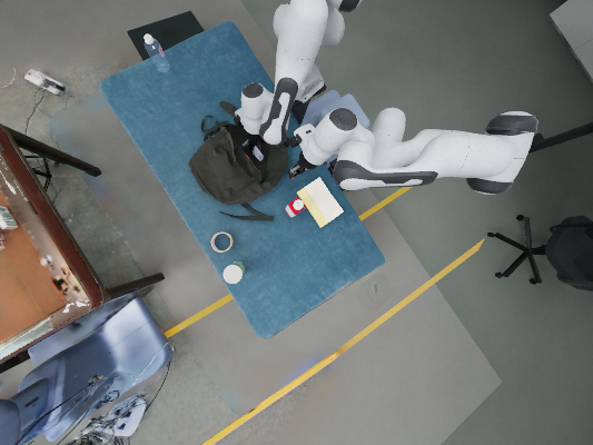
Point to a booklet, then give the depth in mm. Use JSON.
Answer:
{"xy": [318, 194], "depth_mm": 1156}

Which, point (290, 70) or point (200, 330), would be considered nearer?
point (290, 70)

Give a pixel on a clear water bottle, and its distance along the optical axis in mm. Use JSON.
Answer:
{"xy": [157, 49], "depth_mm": 959}

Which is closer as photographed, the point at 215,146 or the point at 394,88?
the point at 215,146

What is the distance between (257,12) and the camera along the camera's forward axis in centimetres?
202.5

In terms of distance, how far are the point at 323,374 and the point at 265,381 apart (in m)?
0.454

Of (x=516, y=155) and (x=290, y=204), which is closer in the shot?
(x=516, y=155)

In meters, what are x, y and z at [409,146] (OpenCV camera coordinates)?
(0.369, -0.247, 0.777)

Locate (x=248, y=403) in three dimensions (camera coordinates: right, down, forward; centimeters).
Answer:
(-35.8, 135.6, 174.6)

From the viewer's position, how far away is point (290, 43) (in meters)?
0.587

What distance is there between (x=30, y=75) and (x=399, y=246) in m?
3.137

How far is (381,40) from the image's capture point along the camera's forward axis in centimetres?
220.6

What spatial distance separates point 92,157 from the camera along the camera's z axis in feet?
5.602

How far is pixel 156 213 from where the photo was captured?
5.740ft

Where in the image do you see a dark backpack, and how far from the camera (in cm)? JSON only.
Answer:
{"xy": [233, 174], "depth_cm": 107.4}

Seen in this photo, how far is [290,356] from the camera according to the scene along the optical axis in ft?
5.993

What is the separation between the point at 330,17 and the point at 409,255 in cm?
183.7

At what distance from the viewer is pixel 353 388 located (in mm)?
1887

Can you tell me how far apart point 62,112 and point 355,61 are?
94.56 inches

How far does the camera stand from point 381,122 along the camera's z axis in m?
0.830
